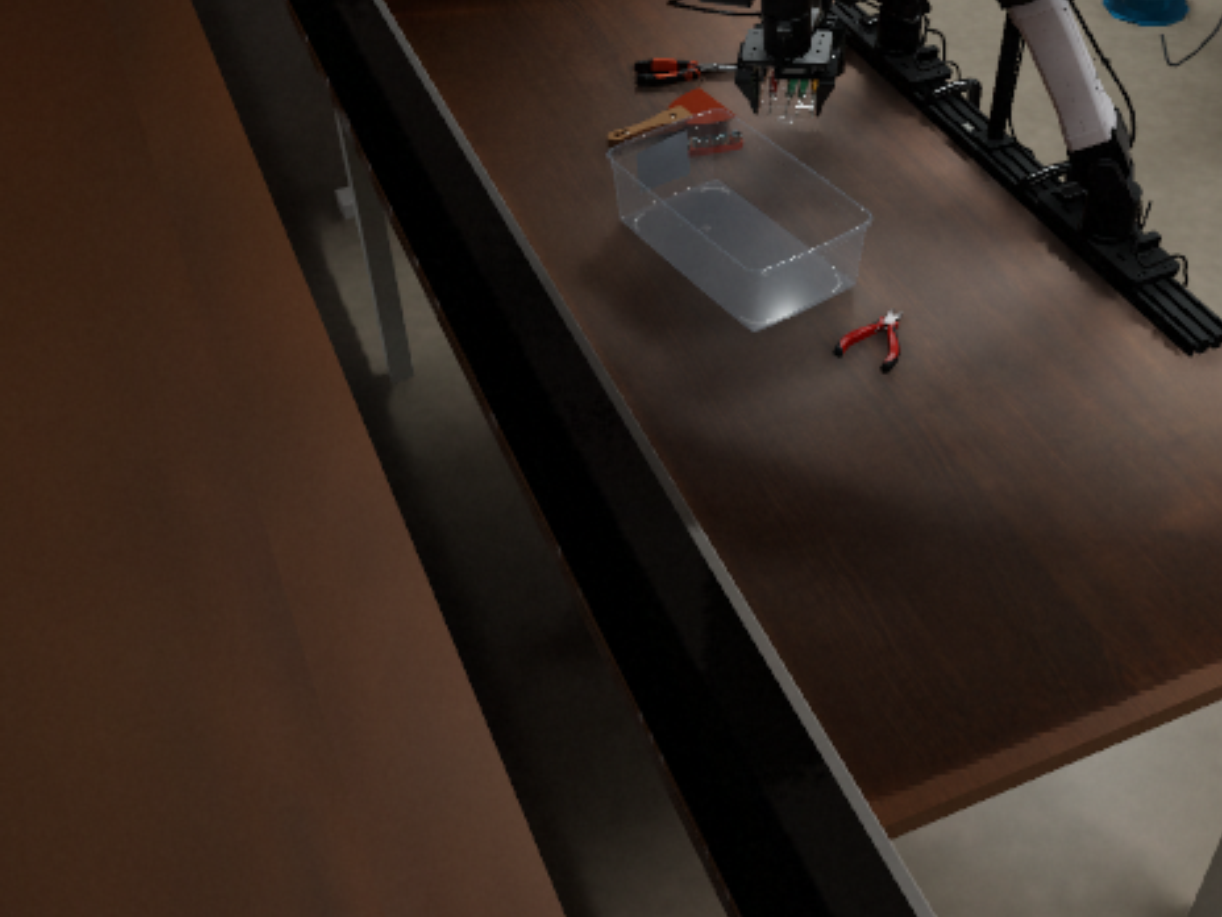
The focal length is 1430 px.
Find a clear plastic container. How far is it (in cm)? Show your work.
Location: (738, 230)
Edge pixels: (684, 273), (785, 152)
Size in pixels = sqrt((785 - 684)^2 + (273 - 152)^2) = 158 px
True size: about 20.1 cm
Distance = focal length * true size / size in pixels = 1430 * 20.1 / 158 = 181.9 cm
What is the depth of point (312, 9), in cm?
144.9
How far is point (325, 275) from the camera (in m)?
2.978
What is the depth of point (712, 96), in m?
2.057
